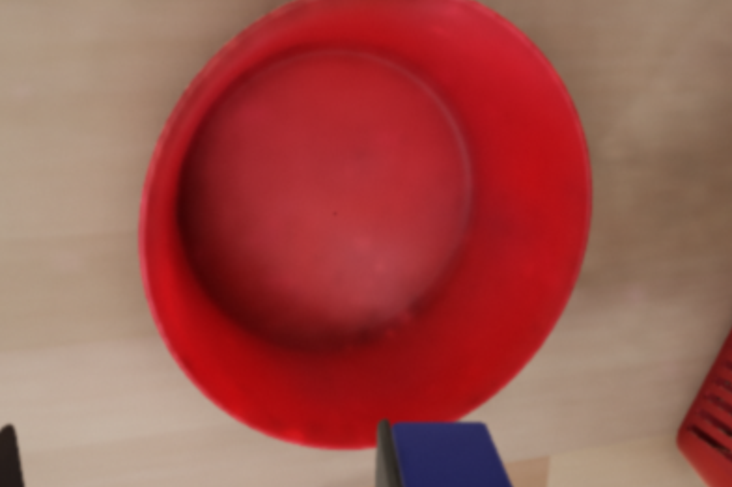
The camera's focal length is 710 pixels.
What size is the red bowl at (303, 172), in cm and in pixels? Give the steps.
Physical span ≈ 11.9 cm
Edge pixels: (194, 385), (535, 44)
Span in the image = sqrt((535 - 194)^2 + (385 - 44)^2) = 482 px
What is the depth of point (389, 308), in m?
0.233
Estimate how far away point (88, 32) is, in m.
0.187
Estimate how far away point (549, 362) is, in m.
0.260
